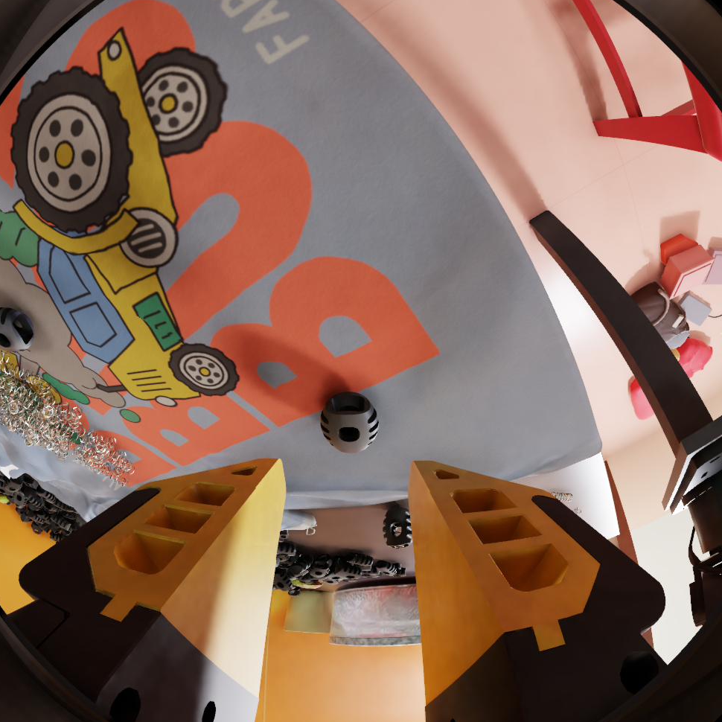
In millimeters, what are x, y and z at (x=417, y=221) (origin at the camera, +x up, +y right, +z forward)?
(26, 11, 63)

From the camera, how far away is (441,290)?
7.4 cm

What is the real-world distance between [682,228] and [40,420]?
0.932 m

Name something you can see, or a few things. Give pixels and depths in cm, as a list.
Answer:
- pink box (693, 273): 47.1 cm
- red stool (664, 128): 24.2 cm
- dark housing (356, 437): 9.9 cm

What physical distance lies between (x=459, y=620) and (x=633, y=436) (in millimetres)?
1504

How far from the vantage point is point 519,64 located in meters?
0.328

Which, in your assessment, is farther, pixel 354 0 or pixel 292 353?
pixel 354 0

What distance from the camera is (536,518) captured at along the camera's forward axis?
54 millimetres

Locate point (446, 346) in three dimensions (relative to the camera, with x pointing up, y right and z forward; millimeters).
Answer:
(4, 21, 87)

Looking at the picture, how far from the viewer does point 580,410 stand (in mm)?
109

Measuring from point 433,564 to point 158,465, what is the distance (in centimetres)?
13.3

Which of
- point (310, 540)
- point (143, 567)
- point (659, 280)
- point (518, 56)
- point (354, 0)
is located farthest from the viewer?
point (659, 280)

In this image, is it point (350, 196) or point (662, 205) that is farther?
point (662, 205)

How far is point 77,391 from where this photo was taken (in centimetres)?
10.0

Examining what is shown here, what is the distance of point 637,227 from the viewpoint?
49.3 cm

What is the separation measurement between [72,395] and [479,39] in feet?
1.823

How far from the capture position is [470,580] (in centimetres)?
4.2

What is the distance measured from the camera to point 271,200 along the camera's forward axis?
2.32 inches
